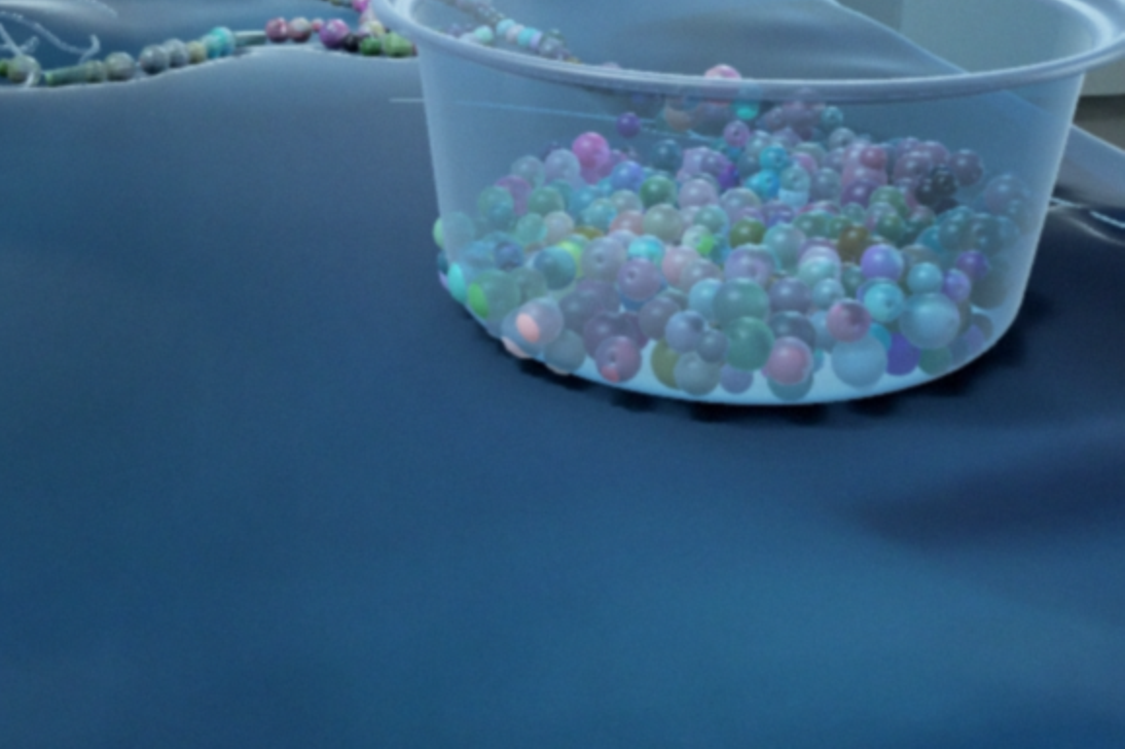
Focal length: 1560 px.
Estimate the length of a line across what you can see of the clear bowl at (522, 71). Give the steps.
Actual span ≈ 10.8 cm
Edge pixels: (434, 165), (1058, 165)
Apparent span = 1058 - 434 = 624 px
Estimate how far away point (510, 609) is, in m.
0.22
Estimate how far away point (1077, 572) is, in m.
0.22
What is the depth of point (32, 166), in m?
0.40
